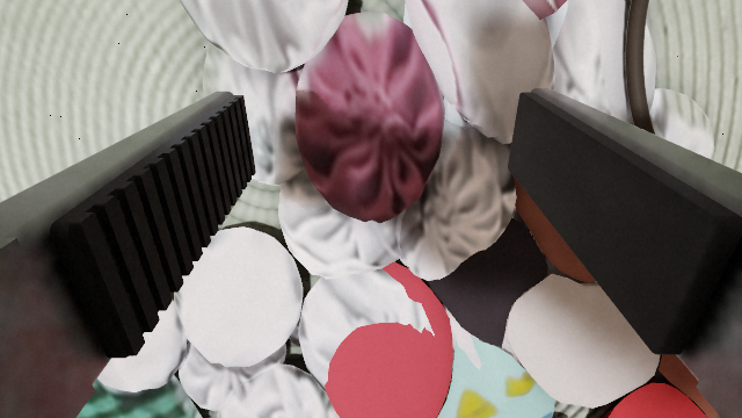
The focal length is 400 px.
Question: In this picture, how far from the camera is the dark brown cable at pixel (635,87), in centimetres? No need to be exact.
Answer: 14 centimetres

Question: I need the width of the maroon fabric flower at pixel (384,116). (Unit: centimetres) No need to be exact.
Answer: 5 centimetres

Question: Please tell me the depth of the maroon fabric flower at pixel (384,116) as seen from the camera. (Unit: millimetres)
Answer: 137 millimetres

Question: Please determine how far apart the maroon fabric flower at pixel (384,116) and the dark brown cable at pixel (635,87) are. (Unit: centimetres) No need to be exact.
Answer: 9 centimetres

